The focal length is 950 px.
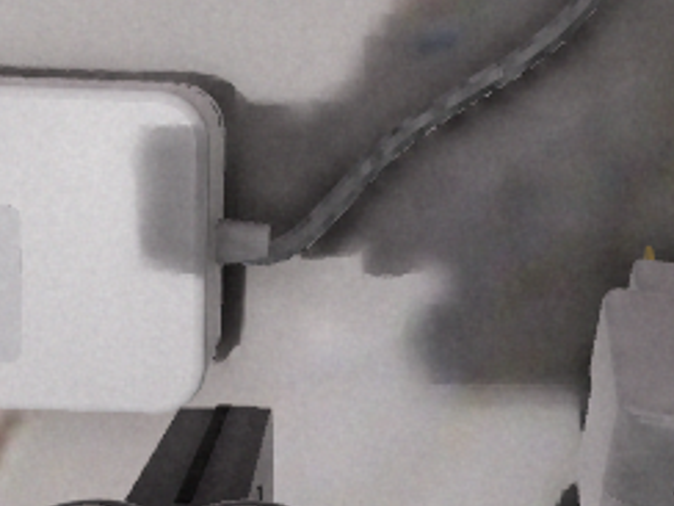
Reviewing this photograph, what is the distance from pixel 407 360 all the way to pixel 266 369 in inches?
1.40

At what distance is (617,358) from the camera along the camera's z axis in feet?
0.597

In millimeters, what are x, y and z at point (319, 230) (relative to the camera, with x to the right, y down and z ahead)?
(-4, -6, 225)

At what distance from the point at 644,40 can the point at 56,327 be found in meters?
0.152

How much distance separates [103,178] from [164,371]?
0.044 meters

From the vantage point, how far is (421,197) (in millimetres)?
234

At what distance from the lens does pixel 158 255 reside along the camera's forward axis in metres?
0.206

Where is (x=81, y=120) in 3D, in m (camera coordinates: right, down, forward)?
(-0.054, -0.028, 0.199)

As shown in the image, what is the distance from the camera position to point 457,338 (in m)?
0.242

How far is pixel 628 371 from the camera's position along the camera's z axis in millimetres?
177

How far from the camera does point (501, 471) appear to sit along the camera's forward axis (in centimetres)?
25.0

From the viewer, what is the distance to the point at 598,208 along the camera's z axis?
23.4 cm

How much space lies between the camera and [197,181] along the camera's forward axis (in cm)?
20.3

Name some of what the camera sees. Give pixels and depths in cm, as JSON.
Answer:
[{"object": "power strip cable", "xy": [354, 186], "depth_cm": 22.6}]
